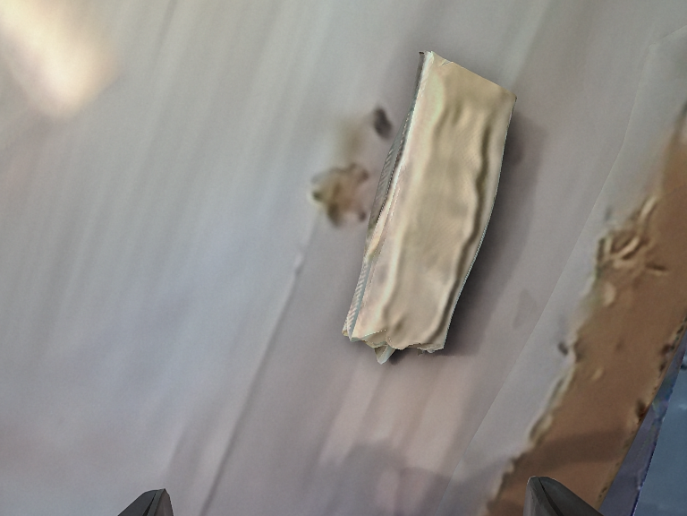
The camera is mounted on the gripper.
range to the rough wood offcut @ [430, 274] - 131 millimetres
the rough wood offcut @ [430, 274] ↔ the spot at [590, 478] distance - 68 millimetres
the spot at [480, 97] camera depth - 124 millimetres
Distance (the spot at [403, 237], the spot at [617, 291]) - 53 millimetres
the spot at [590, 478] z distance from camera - 157 millimetres
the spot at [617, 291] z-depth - 147 millimetres
